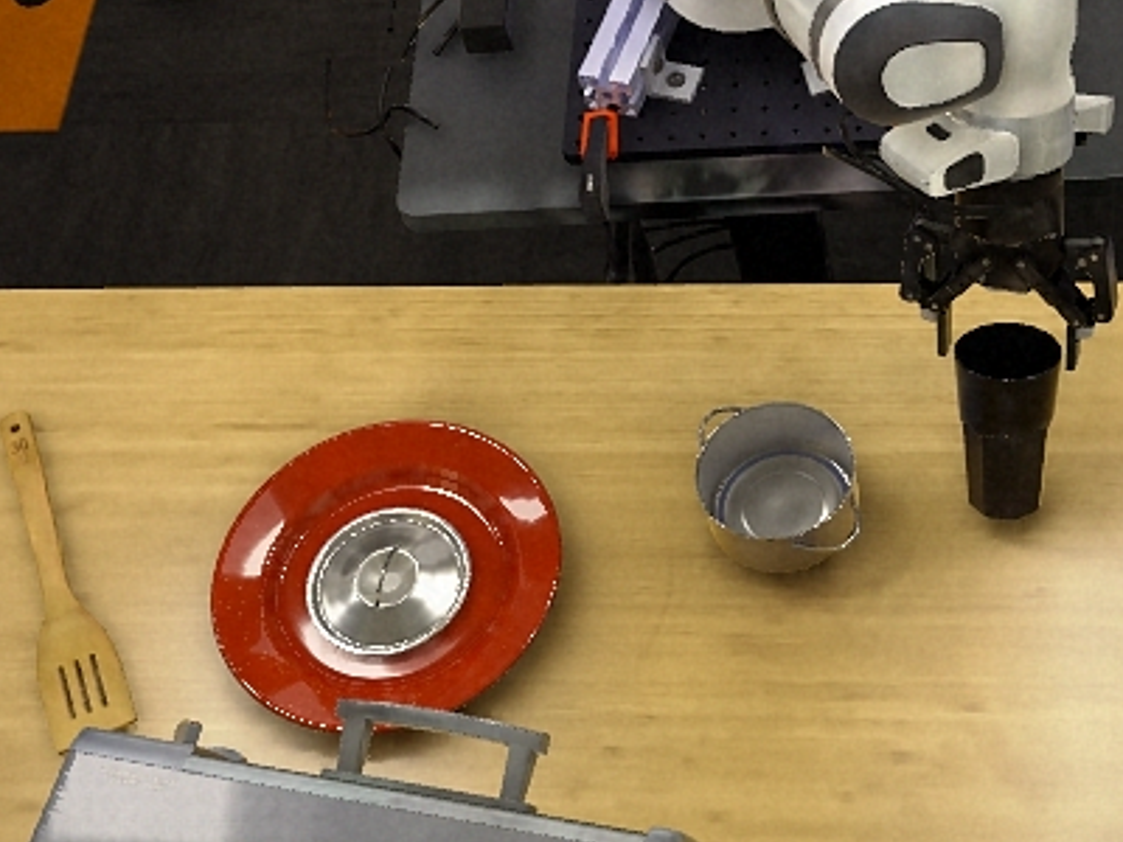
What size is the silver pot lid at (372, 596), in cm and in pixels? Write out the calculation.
Actual size ≈ 12.1 cm
Edges: (328, 641), (447, 522)
Apparent size = sqrt((447 - 328)^2 + (641 - 522)^2) = 168 px
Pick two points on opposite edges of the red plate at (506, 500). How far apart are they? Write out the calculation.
Actual size ≈ 25.7 cm
Edges: (210, 609), (561, 537)
Apparent size = sqrt((561 - 210)^2 + (609 - 537)^2) = 358 px
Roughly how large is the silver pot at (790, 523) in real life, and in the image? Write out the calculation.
Actual size ≈ 12.6 cm
Edges: (777, 402), (777, 571)
Apparent size = 571 - 402 = 169 px
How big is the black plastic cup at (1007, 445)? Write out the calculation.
Actual size ≈ 14.2 cm
Edges: (1007, 323), (1007, 519)
Apparent size = 519 - 323 = 196 px
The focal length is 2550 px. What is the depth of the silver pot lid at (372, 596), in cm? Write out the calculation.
Distance = focal length * actual size / apparent size = 2550 * 12.1 / 168 = 183.7 cm
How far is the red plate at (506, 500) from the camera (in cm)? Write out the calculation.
Distance = focal length * actual size / apparent size = 2550 * 25.7 / 358 = 183.1 cm
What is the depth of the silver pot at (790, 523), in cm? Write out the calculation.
Distance = focal length * actual size / apparent size = 2550 * 12.6 / 169 = 190.1 cm
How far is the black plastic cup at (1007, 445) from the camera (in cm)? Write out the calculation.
Distance = focal length * actual size / apparent size = 2550 * 14.2 / 196 = 184.7 cm
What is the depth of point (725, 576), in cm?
186.2
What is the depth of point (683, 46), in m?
2.12
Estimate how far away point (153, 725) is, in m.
1.82
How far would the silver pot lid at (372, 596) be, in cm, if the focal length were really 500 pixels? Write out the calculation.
Distance = focal length * actual size / apparent size = 500 * 12.1 / 168 = 36.0 cm
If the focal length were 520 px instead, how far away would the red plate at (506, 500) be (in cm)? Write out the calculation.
Distance = focal length * actual size / apparent size = 520 * 25.7 / 358 = 37.3 cm
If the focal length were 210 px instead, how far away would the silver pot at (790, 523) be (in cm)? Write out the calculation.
Distance = focal length * actual size / apparent size = 210 * 12.6 / 169 = 15.7 cm
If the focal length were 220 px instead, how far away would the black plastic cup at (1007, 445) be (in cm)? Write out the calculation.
Distance = focal length * actual size / apparent size = 220 * 14.2 / 196 = 15.9 cm
